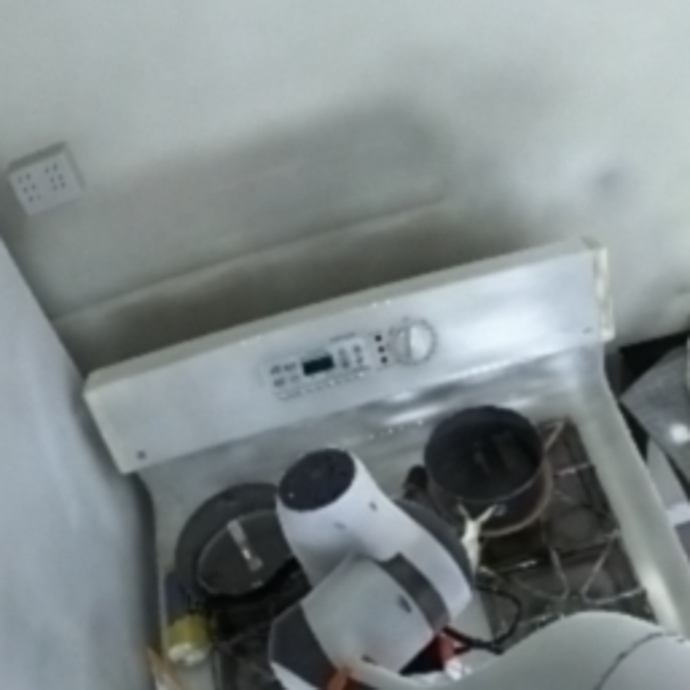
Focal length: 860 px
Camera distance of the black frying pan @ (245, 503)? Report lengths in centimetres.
127
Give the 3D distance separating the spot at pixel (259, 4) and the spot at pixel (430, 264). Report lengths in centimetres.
54
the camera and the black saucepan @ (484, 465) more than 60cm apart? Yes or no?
Yes.
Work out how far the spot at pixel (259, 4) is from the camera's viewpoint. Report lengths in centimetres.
108
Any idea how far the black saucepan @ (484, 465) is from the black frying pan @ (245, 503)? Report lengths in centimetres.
36
